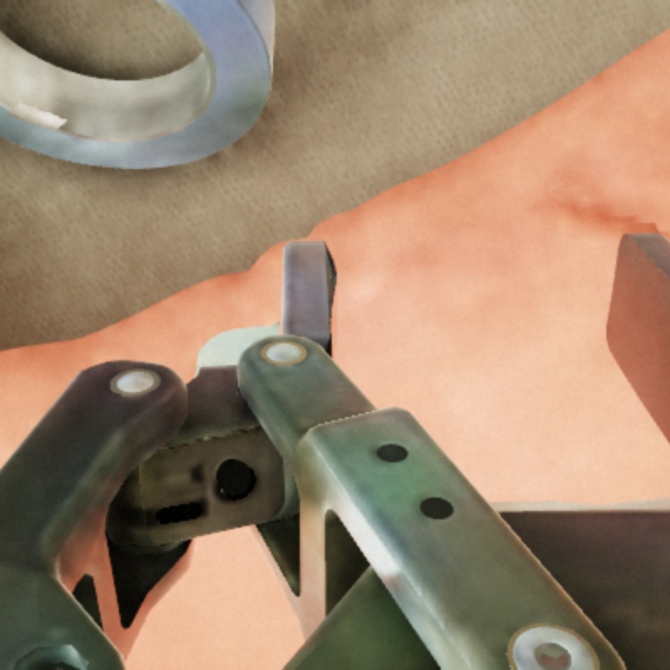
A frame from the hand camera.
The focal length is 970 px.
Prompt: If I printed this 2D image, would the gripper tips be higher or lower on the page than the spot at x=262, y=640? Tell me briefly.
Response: The gripper tips are higher in the 2D image.

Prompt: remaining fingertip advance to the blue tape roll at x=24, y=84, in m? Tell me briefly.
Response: Around 0.16 meters to go.

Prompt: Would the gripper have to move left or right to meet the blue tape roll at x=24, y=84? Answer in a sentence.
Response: For the blue tape roll at x=24, y=84, it's left.

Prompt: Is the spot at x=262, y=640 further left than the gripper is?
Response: Yep

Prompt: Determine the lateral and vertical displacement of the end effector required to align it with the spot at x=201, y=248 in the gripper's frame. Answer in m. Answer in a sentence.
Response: Shift 0.06 meters left and 0.07 meters down.

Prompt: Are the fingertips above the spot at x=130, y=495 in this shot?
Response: Yep.

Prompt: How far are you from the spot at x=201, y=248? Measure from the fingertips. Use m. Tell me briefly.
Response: About 0.20 meters from the spot at x=201, y=248.

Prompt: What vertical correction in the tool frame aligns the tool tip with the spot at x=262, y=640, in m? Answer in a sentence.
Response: Go 0.11 meters down.

